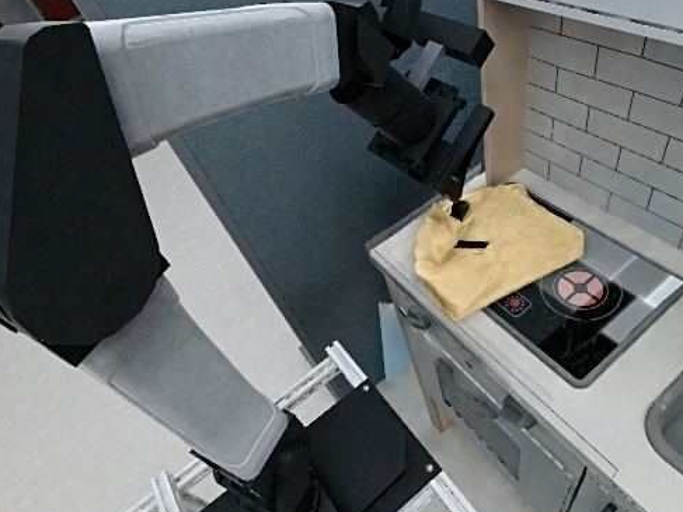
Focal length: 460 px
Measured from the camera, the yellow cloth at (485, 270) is 57.8 cm away.
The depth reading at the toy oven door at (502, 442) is 69.3 cm.
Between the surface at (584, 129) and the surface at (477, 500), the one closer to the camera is the surface at (584, 129).
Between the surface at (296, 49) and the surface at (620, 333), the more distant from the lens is the surface at (620, 333).
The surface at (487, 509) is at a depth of 100.8 cm.
